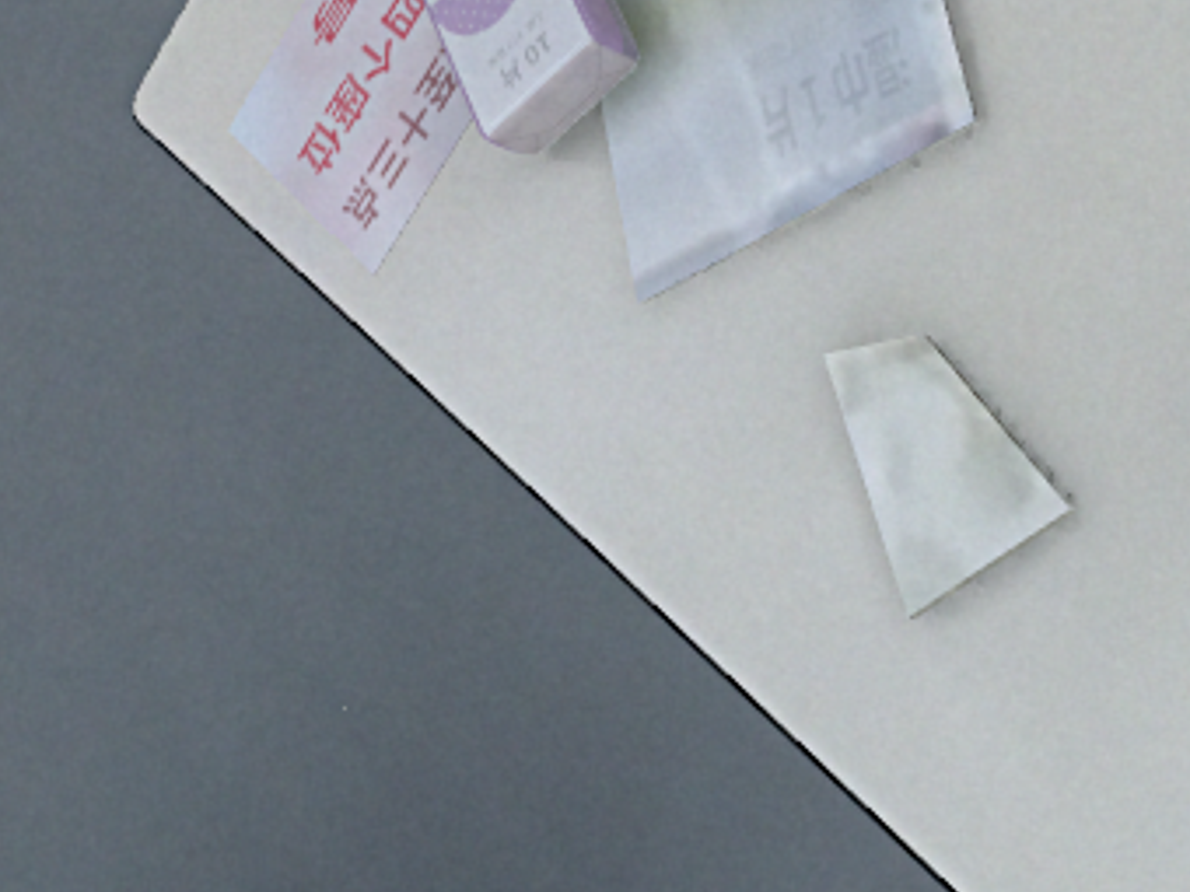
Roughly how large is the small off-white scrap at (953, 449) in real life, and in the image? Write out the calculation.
True span ~ 6.4 cm
Edge pixels: (915, 336), (992, 566)
Apparent span = sqrt((992 - 915)**2 + (566 - 336)**2) = 243 px
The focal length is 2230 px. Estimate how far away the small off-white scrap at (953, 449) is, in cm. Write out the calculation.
Distance = focal length * true span / apparent span = 2230 * 6.4 / 243 = 58.7 cm
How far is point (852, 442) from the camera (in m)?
0.578
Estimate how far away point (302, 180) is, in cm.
75.3
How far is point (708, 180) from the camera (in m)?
0.632
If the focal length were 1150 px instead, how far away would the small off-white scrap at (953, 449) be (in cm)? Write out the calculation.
Distance = focal length * true span / apparent span = 1150 * 6.4 / 243 = 30.3 cm
